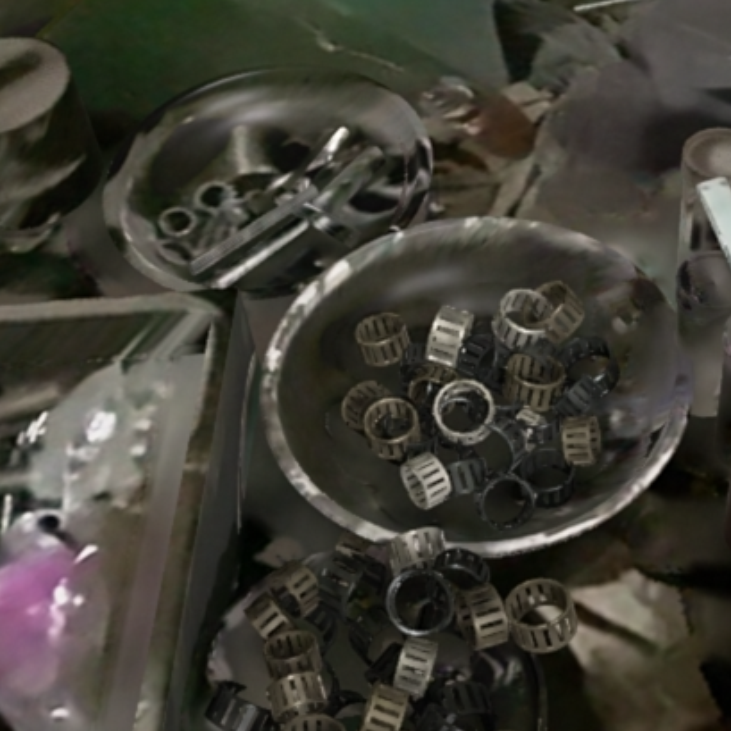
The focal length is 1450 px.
Query: How far back from the lens is the round can at pixel (x=15, y=88)?
[1] 3.833 meters [2] 1.508 meters [3] 2.404 meters [4] 0.946 meters
Result: 4
Query: please estimate depth for the bearing cage at pixel (x=267, y=655)
[1] 4.333 meters [2] 1.240 meters [3] 0.663 meters [4] 2.317 meters
Result: 3
Query: How much distance separates the camera from point (x=726, y=462)?
[1] 0.797 meters [2] 0.379 meters
Result: 1
